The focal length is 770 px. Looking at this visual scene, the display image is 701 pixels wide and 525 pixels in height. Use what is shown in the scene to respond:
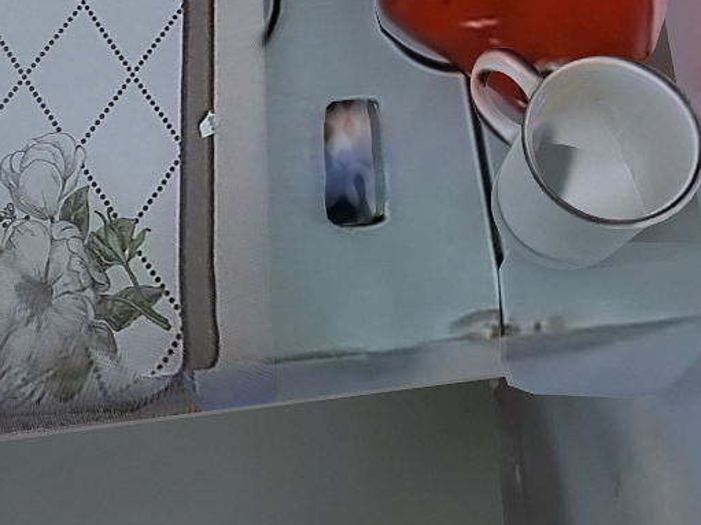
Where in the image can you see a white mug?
(628,125)

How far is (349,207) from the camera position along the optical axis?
46.8cm

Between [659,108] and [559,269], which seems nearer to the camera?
[659,108]

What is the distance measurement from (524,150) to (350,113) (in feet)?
0.48

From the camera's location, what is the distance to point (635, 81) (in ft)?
1.29

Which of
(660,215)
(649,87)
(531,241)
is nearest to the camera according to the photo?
(660,215)

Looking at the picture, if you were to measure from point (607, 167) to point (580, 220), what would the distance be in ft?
0.39

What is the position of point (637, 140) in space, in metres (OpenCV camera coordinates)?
(0.163, -0.069, 0.431)

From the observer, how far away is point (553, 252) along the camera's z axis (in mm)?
429

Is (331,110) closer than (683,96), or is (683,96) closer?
(683,96)

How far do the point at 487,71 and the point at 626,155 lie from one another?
10.7 centimetres

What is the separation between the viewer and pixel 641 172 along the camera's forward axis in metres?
0.44

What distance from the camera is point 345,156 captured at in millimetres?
476

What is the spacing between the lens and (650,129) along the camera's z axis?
41.4 centimetres

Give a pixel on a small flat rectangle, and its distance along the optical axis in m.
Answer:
(346, 158), 0.476 m

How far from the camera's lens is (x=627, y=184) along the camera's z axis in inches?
18.15

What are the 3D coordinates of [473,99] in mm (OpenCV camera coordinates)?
(70, -92, 430)

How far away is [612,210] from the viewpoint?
46.9 cm

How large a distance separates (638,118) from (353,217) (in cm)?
17.2
